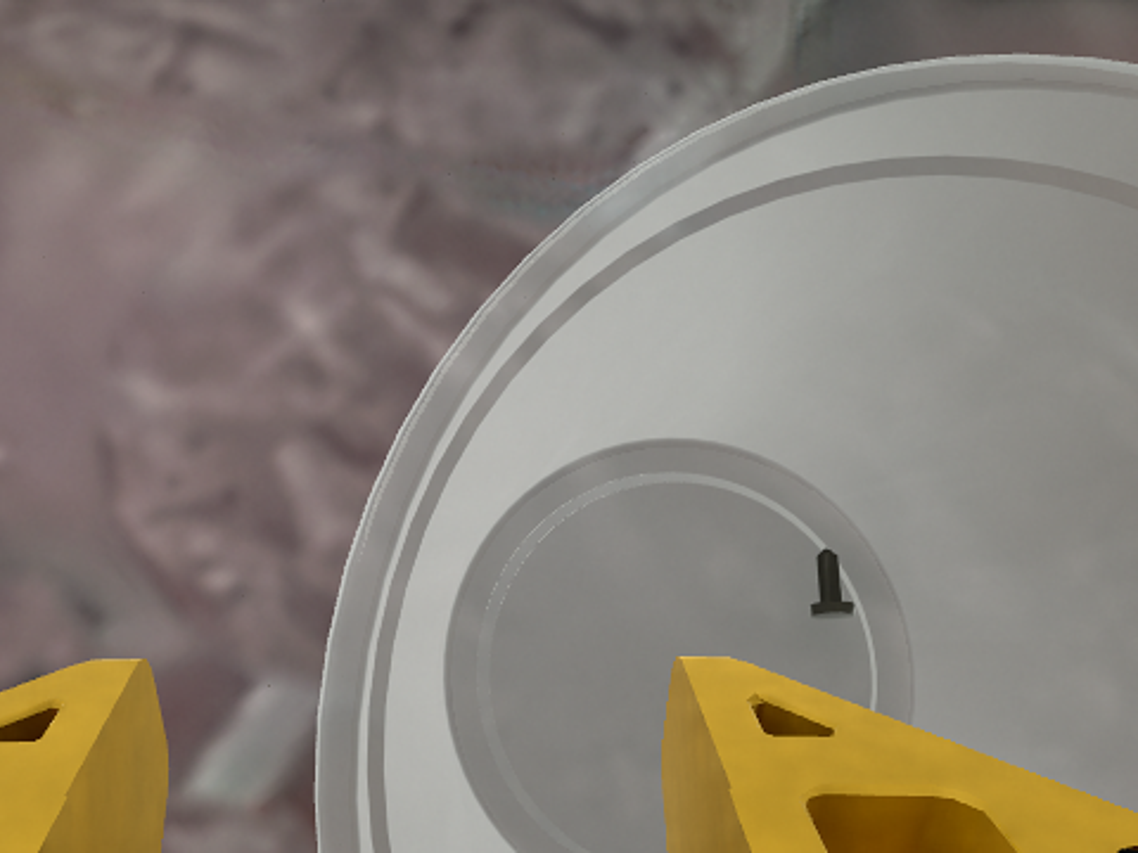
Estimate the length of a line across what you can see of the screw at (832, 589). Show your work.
Actual size ≈ 1.2 cm
Endpoints: (832, 552), (832, 620)
Size in the image = 620 - 552 = 68 px
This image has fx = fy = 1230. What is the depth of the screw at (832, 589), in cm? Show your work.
Distance = focal length * actual size / size in the image = 1230 * 1.2 / 68 = 21.7 cm
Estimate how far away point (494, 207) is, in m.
0.23
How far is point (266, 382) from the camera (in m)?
0.22
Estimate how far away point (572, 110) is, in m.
0.23
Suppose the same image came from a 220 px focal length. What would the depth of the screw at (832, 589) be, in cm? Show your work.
Distance = focal length * actual size / size in the image = 220 * 1.2 / 68 = 3.9 cm
